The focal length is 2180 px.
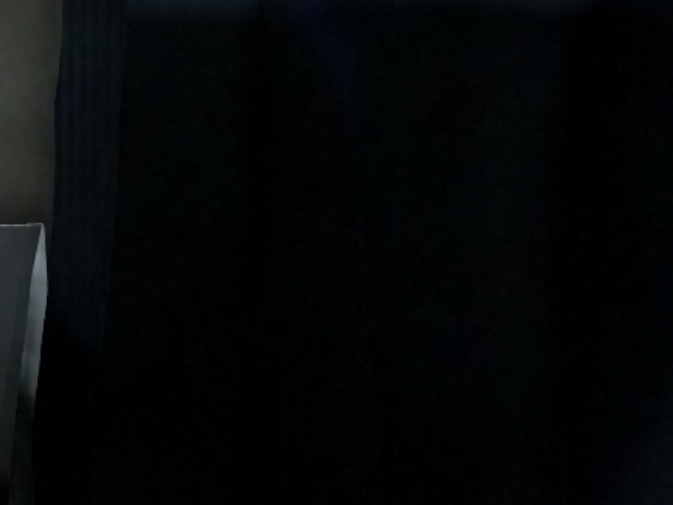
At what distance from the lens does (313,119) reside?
0.425 feet

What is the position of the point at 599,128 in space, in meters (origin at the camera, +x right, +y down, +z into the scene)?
(0.016, -0.008, 0.134)

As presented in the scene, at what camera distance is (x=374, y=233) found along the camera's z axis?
129mm

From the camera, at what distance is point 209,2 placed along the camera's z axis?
12.9cm

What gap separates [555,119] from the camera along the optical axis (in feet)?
0.439

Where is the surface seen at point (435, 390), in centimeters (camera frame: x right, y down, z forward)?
(0.6, 0.8, 13.4)

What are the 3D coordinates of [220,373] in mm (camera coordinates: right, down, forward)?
(-7, 8, 140)

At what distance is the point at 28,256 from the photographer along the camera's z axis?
0.147 metres

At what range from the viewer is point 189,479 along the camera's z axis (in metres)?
0.142

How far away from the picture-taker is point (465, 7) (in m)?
0.126

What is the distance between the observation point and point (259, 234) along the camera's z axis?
0.447 feet

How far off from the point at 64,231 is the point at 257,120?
1.5 centimetres

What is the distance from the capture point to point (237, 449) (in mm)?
142
